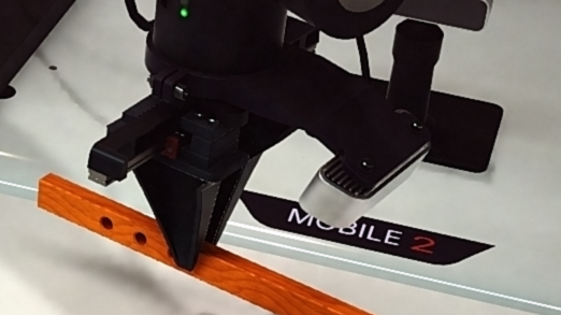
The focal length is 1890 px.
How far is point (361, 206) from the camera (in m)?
0.796
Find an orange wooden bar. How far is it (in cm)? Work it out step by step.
Position in the image: (264, 281)
Edges: (231, 294), (247, 259)
Apparent size = √((247 − 231)² + (294 − 259)²) = 38 px
Real size ≈ 1.8 cm
Distance = focal length × real size / apparent size = 1890 × 1.8 / 38 = 89.5 cm
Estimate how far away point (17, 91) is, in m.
1.122
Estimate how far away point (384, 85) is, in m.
1.170
